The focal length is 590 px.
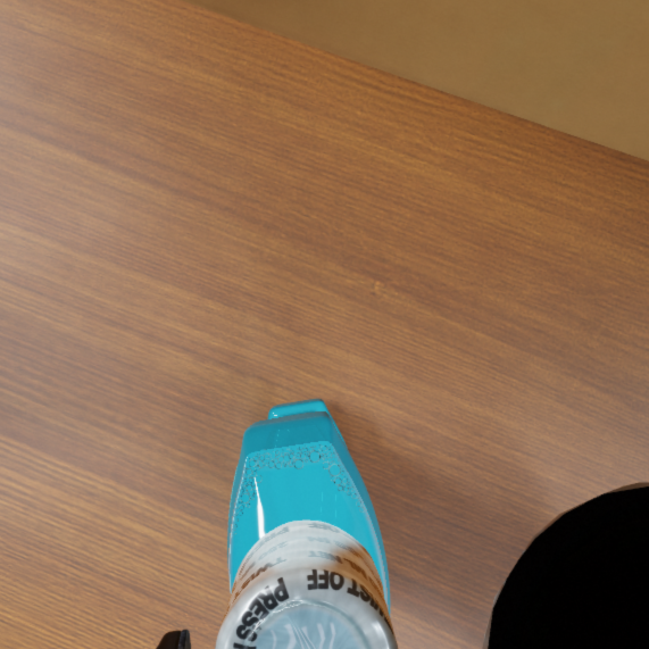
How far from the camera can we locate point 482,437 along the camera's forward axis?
0.277 meters

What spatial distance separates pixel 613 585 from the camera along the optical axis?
1.6 cm

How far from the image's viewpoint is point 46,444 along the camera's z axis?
0.273 meters

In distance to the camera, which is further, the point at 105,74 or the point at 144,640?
the point at 105,74

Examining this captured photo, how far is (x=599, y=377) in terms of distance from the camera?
281mm

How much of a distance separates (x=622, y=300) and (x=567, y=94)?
99mm

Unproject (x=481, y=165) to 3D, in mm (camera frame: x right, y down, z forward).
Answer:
(77, -78, 288)

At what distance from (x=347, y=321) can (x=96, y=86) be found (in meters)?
0.171

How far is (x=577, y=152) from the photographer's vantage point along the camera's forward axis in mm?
290

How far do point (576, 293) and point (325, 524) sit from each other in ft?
0.660

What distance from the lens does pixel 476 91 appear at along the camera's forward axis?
28.1 cm

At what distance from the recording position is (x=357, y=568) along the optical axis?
0.372 ft

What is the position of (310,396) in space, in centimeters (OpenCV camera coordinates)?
(-0.6, 3.3, 27.7)

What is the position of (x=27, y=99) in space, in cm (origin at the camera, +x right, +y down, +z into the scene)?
(-14.7, -11.2, 28.6)

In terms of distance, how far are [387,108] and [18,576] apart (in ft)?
0.905

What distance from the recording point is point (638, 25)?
0.205 metres

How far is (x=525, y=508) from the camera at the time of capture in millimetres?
275

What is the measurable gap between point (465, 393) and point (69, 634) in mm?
205

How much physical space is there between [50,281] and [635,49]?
267 millimetres
